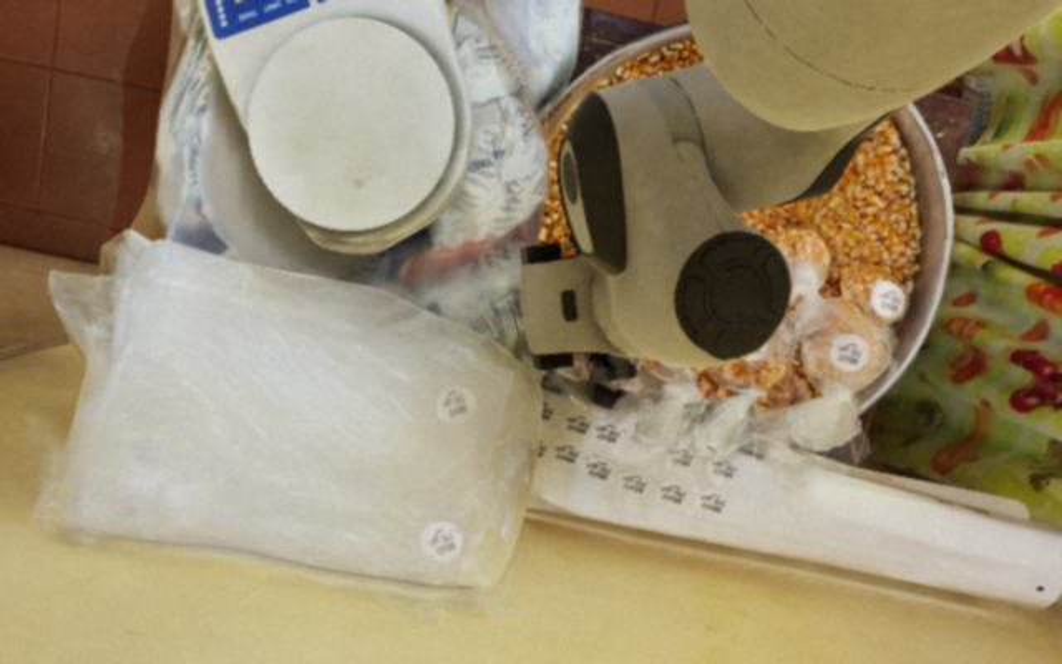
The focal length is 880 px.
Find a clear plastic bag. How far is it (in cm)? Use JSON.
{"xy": [317, 437], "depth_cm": 60.0}
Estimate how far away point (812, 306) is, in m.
0.749
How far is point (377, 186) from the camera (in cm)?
58.9
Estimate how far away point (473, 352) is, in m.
0.629
